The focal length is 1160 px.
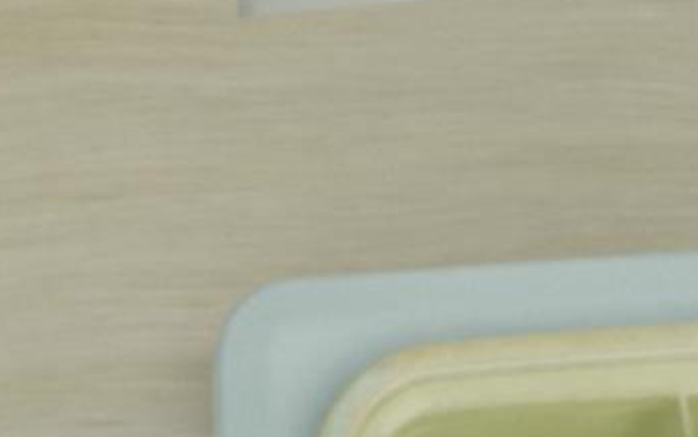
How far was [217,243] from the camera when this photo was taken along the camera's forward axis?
32.6 centimetres

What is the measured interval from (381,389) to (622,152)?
149mm

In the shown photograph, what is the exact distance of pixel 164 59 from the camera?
34.7 centimetres

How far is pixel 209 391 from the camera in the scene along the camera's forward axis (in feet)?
1.02

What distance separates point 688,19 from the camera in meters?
0.35

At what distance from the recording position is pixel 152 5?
354mm

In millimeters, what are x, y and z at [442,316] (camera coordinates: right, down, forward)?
(18, 19, 228)

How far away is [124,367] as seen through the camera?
314mm

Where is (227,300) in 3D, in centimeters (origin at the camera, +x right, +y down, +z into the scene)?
(-3.4, 2.3, 32.0)

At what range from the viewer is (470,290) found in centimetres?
23.2

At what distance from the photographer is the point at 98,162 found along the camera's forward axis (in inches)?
13.21

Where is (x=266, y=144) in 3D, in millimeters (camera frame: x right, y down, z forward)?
(-24, -22, 337)

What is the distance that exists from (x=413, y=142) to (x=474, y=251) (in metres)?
0.04

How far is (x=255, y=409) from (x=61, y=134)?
0.482 ft

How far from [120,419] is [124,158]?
0.08 metres

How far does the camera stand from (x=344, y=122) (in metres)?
0.34
